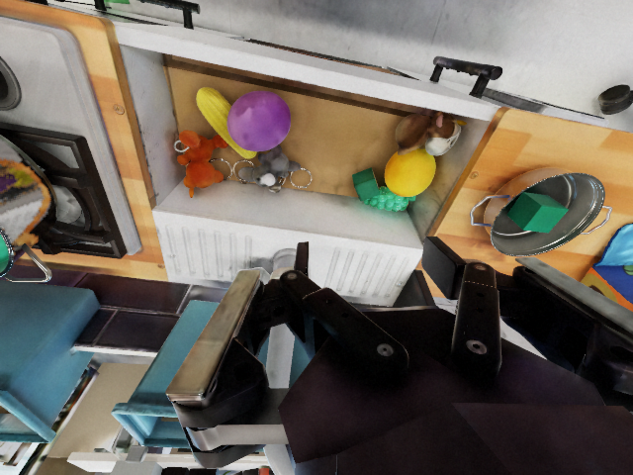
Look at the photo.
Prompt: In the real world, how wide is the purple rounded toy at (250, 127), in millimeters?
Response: 65 mm

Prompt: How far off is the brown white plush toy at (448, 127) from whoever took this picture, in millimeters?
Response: 265 mm

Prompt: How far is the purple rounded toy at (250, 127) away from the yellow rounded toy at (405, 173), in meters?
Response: 0.177 m

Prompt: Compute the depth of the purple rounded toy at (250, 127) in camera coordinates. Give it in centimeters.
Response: 25.9 cm

